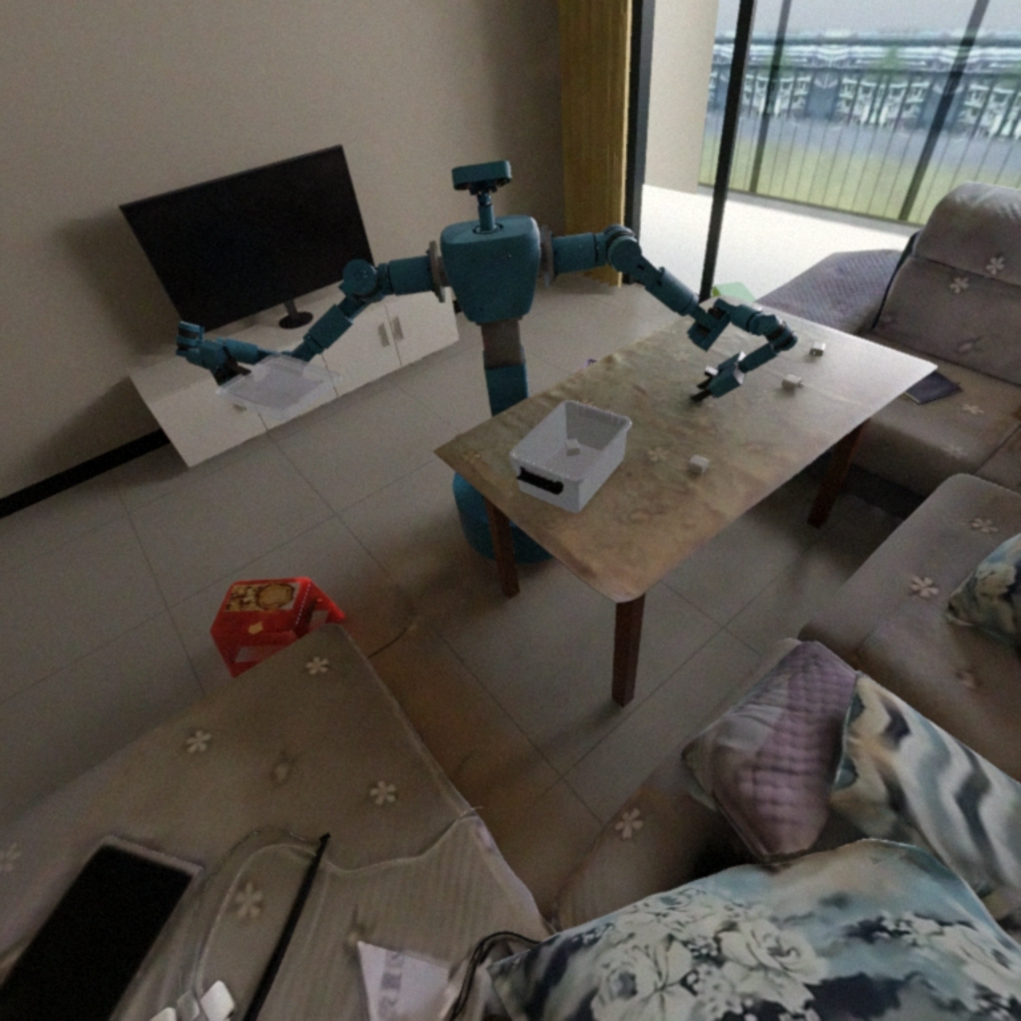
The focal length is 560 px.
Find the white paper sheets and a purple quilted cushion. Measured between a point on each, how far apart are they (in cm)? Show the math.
White paper sheets: at (419, 988), depth ≈ 107.5 cm
Purple quilted cushion: at (778, 807), depth ≈ 111.2 cm
Difference across the image ≈ 78.2 cm
Depth difference = 111.2 − 107.5 = 3.7 cm
Distance = √(difference across the image² + depth difference²) = √(78.2² + 3.7²) = 78.3 cm
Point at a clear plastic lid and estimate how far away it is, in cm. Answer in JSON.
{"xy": [267, 383], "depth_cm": 157.2}
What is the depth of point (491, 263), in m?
1.597
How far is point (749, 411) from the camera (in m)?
1.714
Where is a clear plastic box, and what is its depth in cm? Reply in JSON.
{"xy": [541, 471], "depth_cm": 142.3}
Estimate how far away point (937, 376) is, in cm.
224.5
